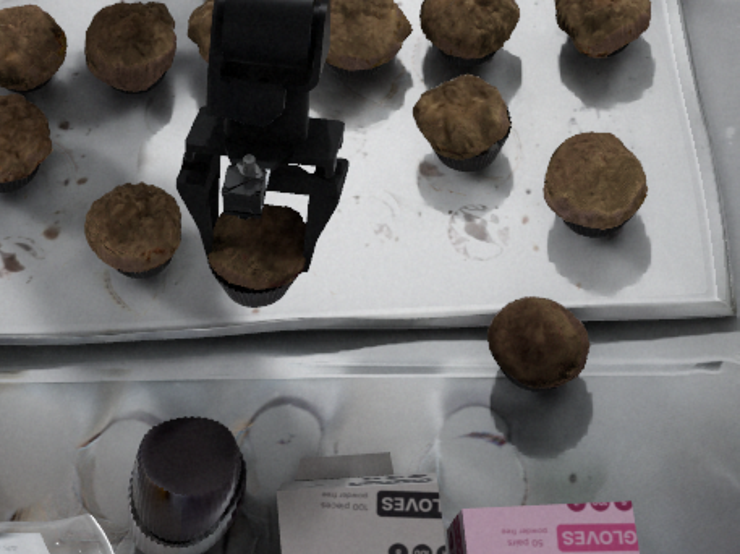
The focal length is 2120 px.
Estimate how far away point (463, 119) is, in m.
1.632
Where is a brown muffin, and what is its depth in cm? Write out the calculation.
Pixel: (131, 248)
Endpoints: (92, 203), (176, 250)
Span in pixels = sqrt((176 - 92)^2 + (250 - 203)^2) = 96 px
True span ≈ 7.6 cm
Depth = focal length * true span / span in pixels = 2120 * 7.6 / 96 = 167.8 cm
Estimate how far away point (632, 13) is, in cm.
168.1
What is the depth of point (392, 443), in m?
1.559
